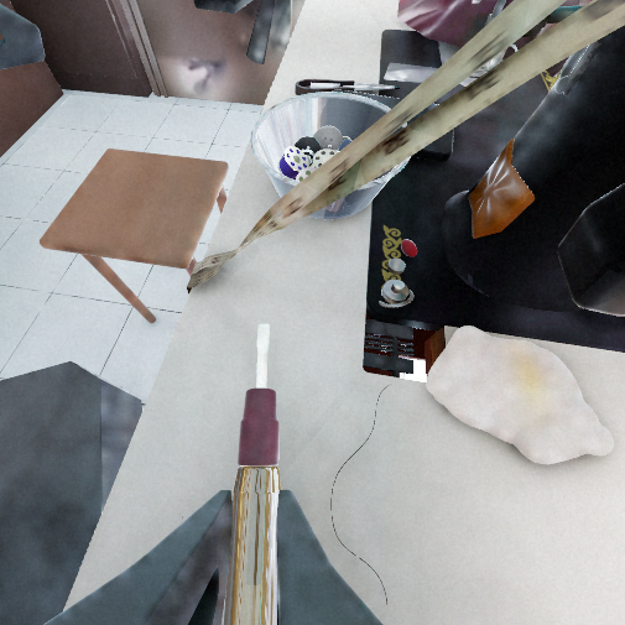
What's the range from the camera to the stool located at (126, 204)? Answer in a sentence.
The stool located at (126, 204) has a depth from the camera of 59.0 centimetres.
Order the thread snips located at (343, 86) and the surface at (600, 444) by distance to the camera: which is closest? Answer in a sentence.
Comparing the thread snips located at (343, 86) and the surface at (600, 444), the smaller distance from the camera belongs to the surface at (600, 444).
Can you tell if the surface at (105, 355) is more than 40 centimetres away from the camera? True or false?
True
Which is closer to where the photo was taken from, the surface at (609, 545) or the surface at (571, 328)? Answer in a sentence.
Of the surface at (609, 545) and the surface at (571, 328), the one in front from the camera's view is the surface at (609, 545).
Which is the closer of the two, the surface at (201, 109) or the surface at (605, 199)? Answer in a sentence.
In the depth comparison of the surface at (201, 109) and the surface at (605, 199), the closer one is the surface at (605, 199).
